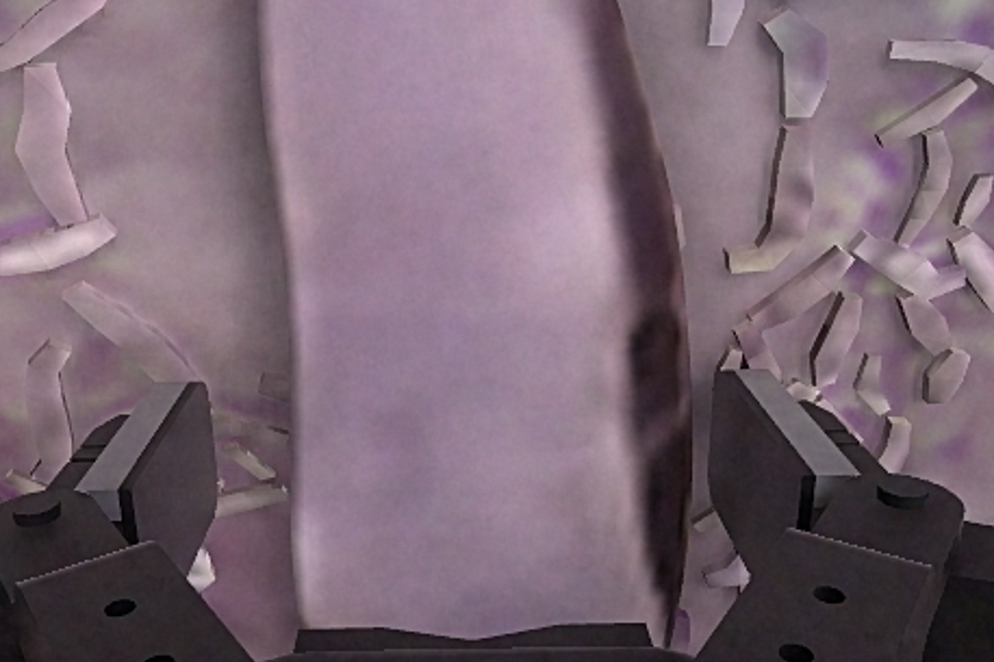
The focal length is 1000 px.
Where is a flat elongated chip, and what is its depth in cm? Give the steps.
Pixel: (500, 246)
Endpoints: (273, 186), (663, 159)
Size in pixels = sqrt((663 - 273)^2 + (186 - 159)^2) = 391 px
Physical size: about 4.8 cm
Depth = focal length * physical size / size in pixels = 1000 * 4.8 / 391 = 12.3 cm
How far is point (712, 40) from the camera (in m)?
0.133
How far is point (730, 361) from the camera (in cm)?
15.3
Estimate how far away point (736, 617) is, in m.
0.078
